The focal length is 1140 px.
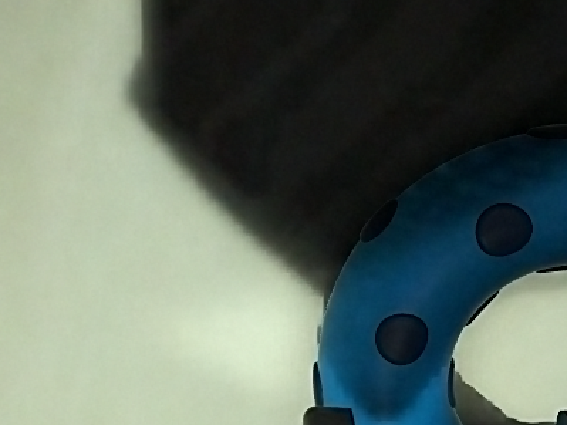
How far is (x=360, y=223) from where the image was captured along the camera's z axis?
239 millimetres

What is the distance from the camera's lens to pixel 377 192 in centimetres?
23.8

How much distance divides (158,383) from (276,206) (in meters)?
0.047

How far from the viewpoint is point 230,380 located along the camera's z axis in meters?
0.246

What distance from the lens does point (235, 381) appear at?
246 millimetres

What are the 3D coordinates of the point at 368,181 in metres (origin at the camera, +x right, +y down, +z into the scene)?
(0.017, -0.006, 0.237)

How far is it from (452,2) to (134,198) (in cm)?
7.5

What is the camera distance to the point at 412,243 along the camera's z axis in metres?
0.215

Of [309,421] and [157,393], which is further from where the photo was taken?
[157,393]

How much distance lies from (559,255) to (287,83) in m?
0.063

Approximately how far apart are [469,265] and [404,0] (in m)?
0.055

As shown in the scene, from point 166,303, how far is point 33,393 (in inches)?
1.42

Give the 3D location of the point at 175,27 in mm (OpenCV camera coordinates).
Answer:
(-22, -37, 228)

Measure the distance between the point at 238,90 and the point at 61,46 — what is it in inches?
1.44

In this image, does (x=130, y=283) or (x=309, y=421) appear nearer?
(x=309, y=421)

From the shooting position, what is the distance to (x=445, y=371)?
22.4 centimetres

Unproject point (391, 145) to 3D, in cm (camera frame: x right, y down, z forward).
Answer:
(2.2, -1.4, 23.6)

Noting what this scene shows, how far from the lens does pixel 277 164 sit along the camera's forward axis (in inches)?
9.28

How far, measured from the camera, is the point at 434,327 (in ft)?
0.710

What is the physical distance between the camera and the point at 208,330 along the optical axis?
0.243m
